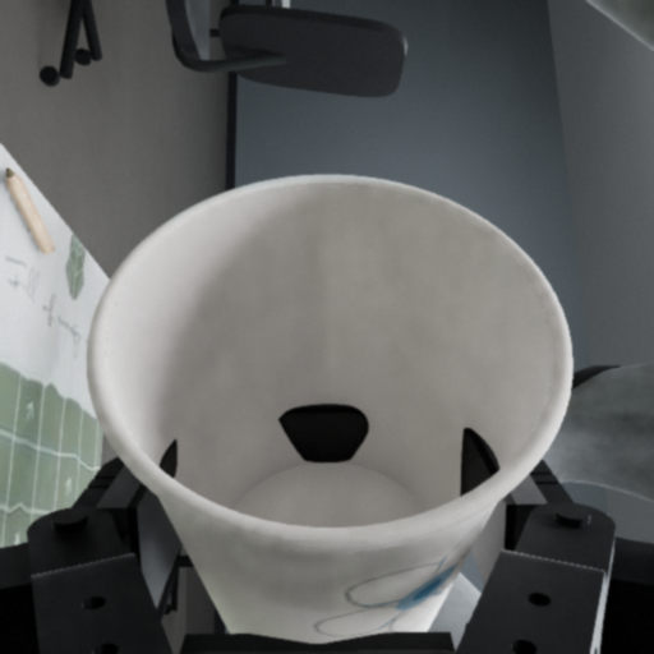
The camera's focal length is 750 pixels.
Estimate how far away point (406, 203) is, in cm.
14.0
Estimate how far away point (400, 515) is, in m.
0.176
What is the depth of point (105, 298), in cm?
11.8
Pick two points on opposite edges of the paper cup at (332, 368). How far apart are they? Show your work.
Actual span: about 7.7 cm
Opposite edges: (221, 193), (460, 570)
Span in pixels = sqrt((460 - 221)^2 + (570 - 193)^2) = 446 px
